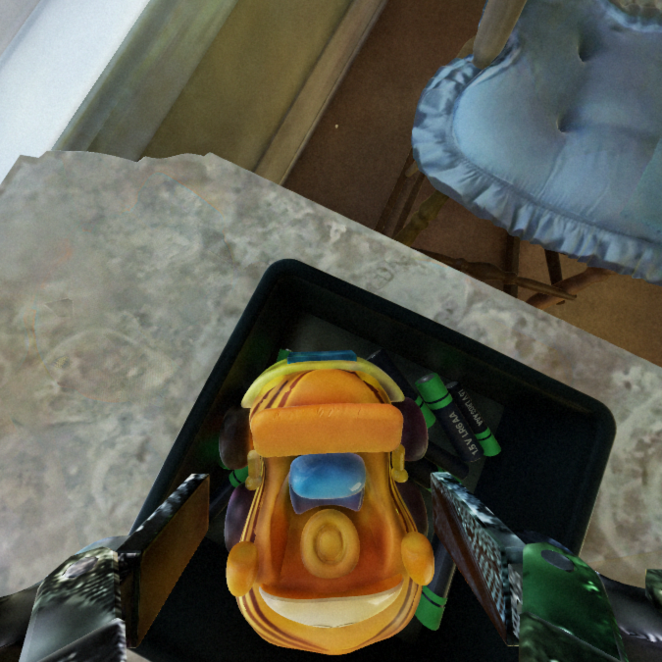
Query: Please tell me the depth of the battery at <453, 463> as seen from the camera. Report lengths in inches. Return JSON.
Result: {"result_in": 5.6}
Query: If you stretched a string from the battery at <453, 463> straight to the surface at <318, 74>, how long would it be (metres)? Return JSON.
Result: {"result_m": 0.947}
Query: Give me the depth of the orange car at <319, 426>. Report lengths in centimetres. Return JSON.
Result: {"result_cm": 7.5}
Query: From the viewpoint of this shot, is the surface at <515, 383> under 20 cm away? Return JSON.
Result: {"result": true}
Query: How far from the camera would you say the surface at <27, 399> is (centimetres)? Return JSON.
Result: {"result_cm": 14.4}
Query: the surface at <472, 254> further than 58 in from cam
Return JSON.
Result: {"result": false}
